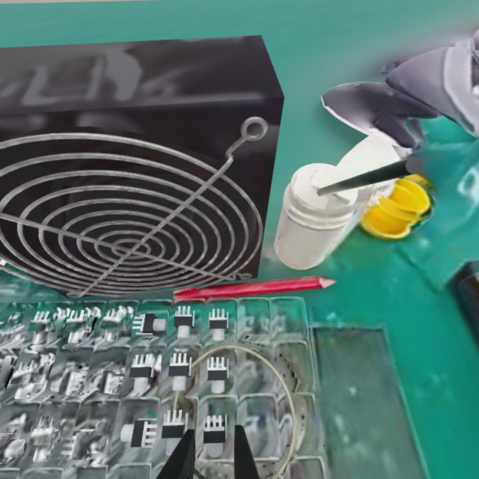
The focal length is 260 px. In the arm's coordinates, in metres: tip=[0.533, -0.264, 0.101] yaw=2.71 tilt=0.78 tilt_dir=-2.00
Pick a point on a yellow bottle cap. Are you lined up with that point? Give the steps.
Yellow bottle cap: at (399, 219)
Where the gripper would land if it went straight down: (215, 438)
Gap right in the image ~ 0.114 m
Gap up in the image ~ 0.115 m
Image right, in the arm's axes = (cos(yaw), sin(yaw)) = (cos(2.71), sin(2.71)) = (-0.908, 0.418)
Image up, in the arm's axes = (-sin(yaw), cos(yaw)) = (-0.418, -0.908)
Move = gap right * image right + gap up * image up = 0.114 * (-0.908, 0.418) + 0.115 * (-0.418, -0.908) = (-0.152, -0.057) m
Goal = tip + move = (0.533, -0.264) + (-0.152, -0.057) = (0.381, -0.321) m
Length of the move = sqrt((-0.152)**2 + (-0.057)**2) = 0.162 m
Lined up (within 0.02 m)? 0.162 >= 0.02, so no
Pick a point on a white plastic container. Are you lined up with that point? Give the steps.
White plastic container: at (310, 239)
Where the gripper would land if it went straight down: (215, 438)
Gap right in the image ~ 0.048 m
Gap up in the image ~ 0.088 m
Image right, in the arm's axes = (cos(yaw), sin(yaw)) = (cos(2.71), sin(2.71)) = (-0.908, 0.418)
Image up, in the arm's axes = (-sin(yaw), cos(yaw)) = (-0.418, -0.908)
Move = gap right * image right + gap up * image up = 0.048 * (-0.908, 0.418) + 0.088 * (-0.418, -0.908) = (-0.080, -0.060) m
Goal = tip + move = (0.533, -0.264) + (-0.080, -0.060) = (0.453, -0.324) m
Length of the move = sqrt((-0.080)**2 + (-0.060)**2) = 0.100 m
Lined up (within 0.02 m)? 0.100 >= 0.02, so no
